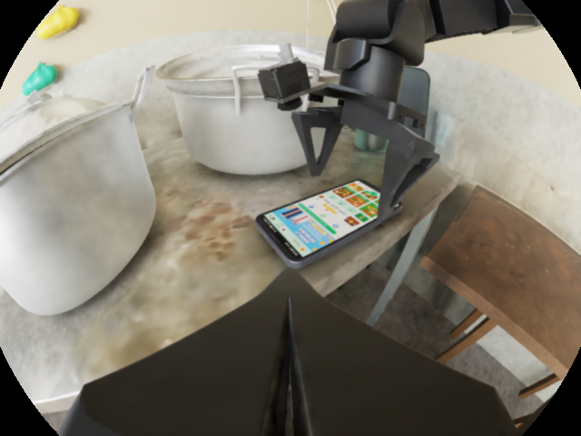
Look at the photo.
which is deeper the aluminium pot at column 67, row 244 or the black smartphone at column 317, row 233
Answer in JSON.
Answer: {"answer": "black smartphone"}
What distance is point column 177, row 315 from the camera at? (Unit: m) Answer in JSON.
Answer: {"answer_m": 0.146}
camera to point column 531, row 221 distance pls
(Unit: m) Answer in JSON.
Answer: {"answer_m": 0.436}
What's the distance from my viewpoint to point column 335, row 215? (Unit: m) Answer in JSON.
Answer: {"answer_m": 0.229}
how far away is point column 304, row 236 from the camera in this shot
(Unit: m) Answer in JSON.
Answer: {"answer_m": 0.204}
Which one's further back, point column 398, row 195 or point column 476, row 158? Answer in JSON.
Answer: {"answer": "point column 476, row 158"}
